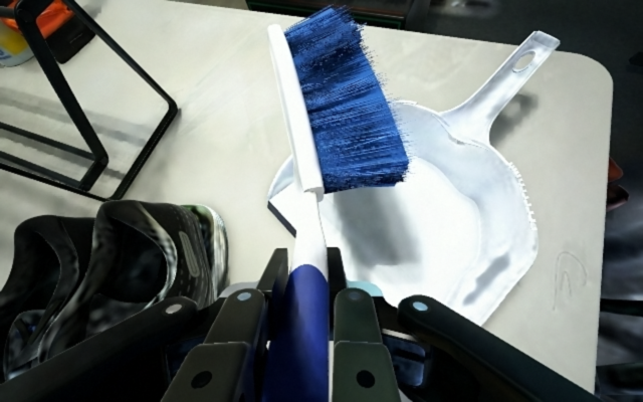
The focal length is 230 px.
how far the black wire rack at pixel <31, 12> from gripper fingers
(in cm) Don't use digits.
Thirty-five centimetres.
